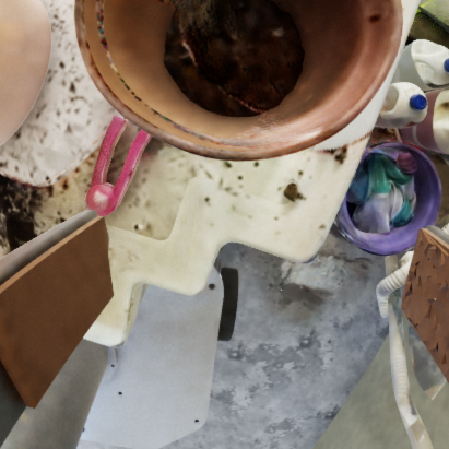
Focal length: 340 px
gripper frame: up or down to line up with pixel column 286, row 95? It's up in the gripper's frame.
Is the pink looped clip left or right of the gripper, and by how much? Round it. Probably 3 in left.
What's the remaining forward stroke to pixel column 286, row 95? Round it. Approximately 4 in.
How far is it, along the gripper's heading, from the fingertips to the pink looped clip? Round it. Roughly 4 in.
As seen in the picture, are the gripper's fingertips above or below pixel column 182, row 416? The gripper's fingertips appear above pixel column 182, row 416 in the picture.
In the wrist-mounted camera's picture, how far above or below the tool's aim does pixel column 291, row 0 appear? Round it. About 4 in up.
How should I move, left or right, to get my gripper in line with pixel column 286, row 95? Right.
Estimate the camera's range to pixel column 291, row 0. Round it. It's about 5 in away.
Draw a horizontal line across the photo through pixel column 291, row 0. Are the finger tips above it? No.
